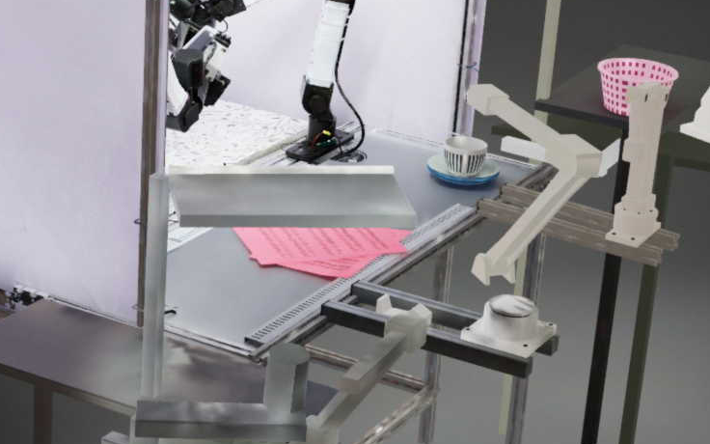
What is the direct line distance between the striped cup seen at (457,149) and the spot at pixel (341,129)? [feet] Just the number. 1.2
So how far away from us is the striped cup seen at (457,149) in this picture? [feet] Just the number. 13.6
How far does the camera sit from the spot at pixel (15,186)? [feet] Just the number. 11.3
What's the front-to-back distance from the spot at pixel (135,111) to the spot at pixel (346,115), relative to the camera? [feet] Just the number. 4.2
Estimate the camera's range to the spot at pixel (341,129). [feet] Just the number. 14.4
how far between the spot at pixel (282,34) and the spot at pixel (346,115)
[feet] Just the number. 0.8
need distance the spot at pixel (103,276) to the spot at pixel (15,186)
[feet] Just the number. 0.7
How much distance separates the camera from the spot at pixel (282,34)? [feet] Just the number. 15.0
